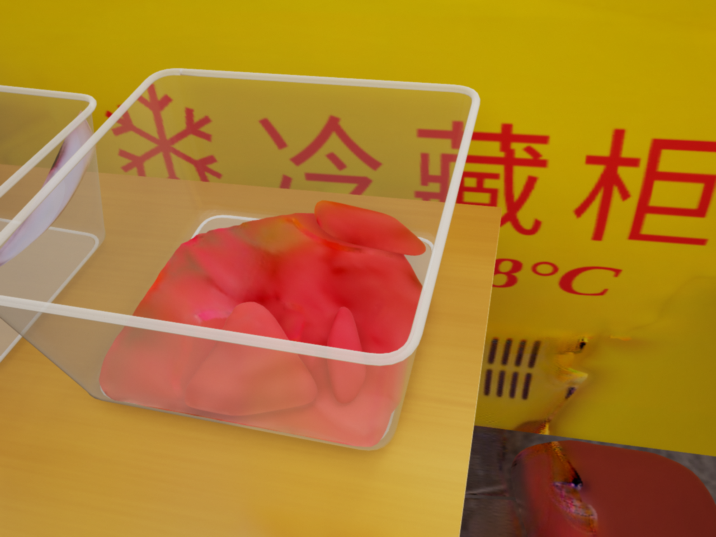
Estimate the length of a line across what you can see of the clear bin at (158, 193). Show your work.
Real span ≈ 33.0 cm
Edge pixels: (34, 196), (437, 272)
Span in pixels = sqrt((437 - 34)^2 + (272 - 196)^2) = 410 px
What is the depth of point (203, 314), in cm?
56.7
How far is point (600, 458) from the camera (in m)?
0.961
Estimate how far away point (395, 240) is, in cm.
60.3
